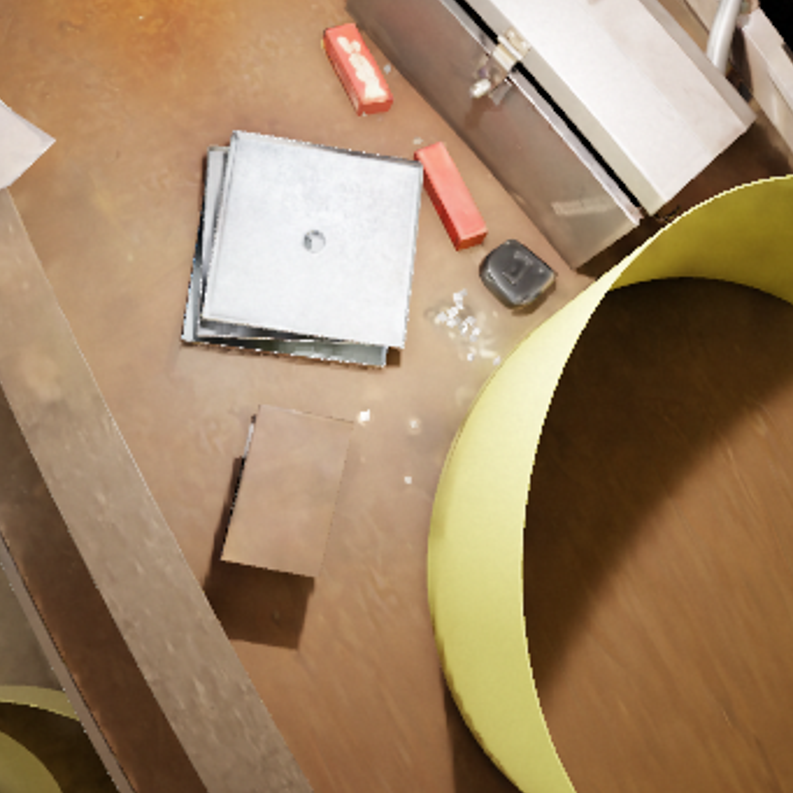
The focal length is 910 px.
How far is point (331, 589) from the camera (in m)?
0.962
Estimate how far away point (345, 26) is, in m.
1.133
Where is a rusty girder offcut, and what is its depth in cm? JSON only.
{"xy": [277, 466], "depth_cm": 90.4}
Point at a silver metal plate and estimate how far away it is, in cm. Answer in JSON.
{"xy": [359, 201], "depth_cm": 107.3}
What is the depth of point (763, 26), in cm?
113.1
